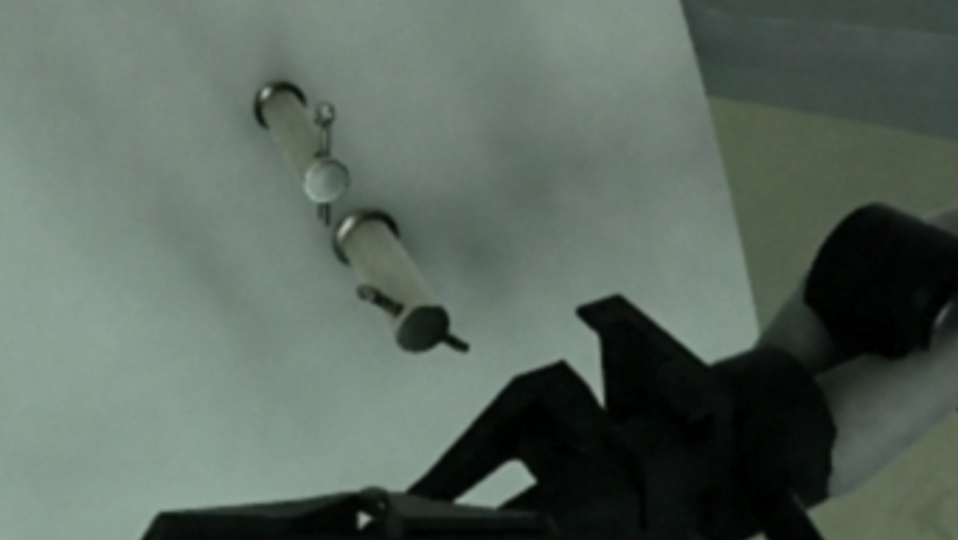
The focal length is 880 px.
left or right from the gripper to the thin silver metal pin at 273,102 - Left.
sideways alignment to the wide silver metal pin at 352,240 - Left by 0.6 in.
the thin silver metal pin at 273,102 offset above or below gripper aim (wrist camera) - Up by 3.5 in.
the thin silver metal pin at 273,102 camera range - 11.2 in.
